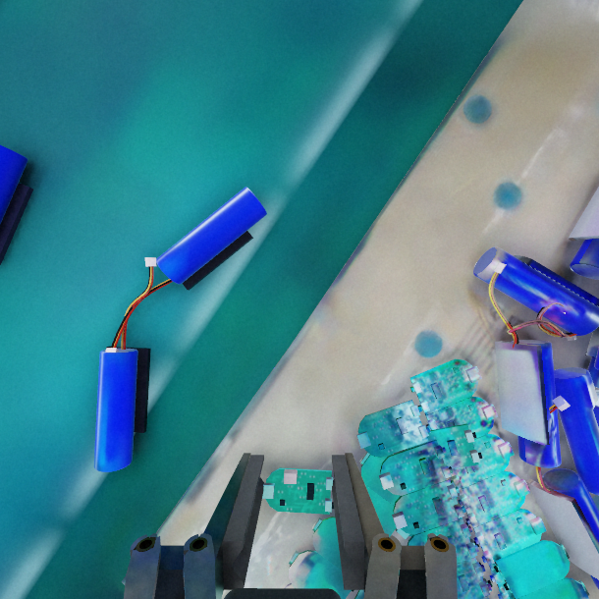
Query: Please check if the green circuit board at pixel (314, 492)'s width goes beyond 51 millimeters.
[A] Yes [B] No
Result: B
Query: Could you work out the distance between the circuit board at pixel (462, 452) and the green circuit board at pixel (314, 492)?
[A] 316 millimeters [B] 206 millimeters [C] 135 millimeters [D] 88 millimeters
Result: D
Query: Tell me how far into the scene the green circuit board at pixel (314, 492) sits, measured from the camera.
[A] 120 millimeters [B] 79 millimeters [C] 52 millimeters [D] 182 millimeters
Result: D
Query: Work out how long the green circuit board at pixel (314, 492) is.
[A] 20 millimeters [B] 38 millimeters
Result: B
